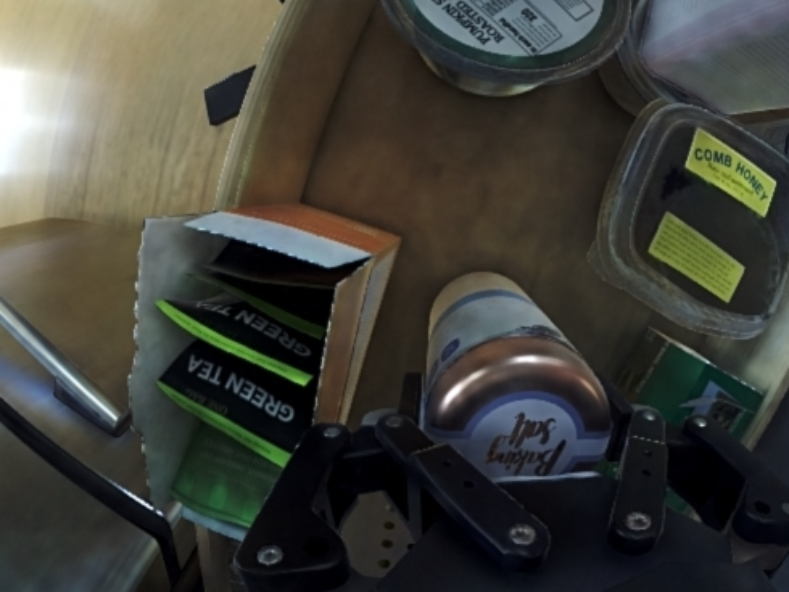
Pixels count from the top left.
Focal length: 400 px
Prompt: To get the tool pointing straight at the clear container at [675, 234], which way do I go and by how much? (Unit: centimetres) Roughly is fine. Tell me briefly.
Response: Shift 9 centimetres to the right and 7 centimetres up.

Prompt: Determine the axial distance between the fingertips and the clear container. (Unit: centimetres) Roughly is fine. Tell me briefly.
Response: About 3 centimetres.

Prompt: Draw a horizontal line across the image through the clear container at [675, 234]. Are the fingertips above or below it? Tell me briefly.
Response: The fingertips appear below the clear container at [675, 234] in the image.

